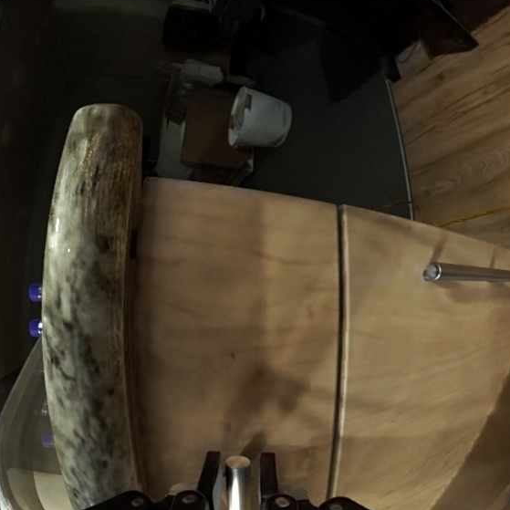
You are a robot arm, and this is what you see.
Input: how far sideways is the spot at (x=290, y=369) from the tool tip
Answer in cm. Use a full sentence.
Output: Centering the tool tip on the spot at (x=290, y=369) calls for a sideways translation of 2.6 cm to the right.
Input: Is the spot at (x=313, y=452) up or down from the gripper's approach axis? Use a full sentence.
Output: To aim directly at the spot at (x=313, y=452), the end effector must shift, in its own frame, down.
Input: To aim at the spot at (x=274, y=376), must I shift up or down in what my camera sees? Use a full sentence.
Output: To be aimed dead at the spot at (x=274, y=376), I should move in my camera view up.
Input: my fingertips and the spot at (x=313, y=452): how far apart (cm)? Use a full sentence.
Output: The gap from the gripper tips to the spot at (x=313, y=452) is around 5.8 cm.
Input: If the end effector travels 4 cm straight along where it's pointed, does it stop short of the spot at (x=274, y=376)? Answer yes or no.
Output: No.
